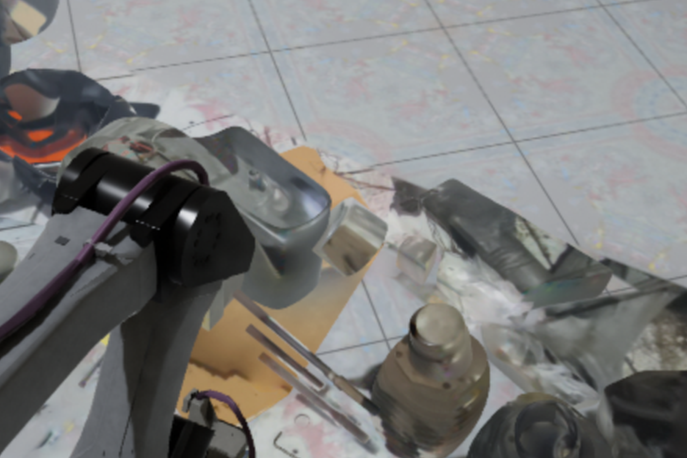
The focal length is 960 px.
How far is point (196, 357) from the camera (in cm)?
110.4
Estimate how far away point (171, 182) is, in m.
0.576
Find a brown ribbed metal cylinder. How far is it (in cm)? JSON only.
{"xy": [420, 407], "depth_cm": 100.2}
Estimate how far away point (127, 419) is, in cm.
64.7
